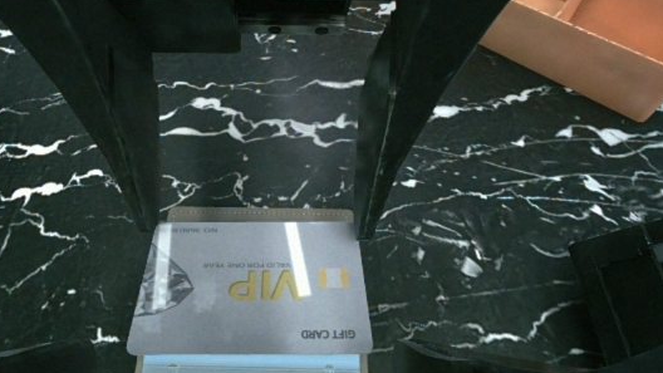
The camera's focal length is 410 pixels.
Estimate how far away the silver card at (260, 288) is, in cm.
15.5
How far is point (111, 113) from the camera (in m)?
0.14
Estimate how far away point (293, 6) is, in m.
0.17
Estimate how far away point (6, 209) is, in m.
0.24
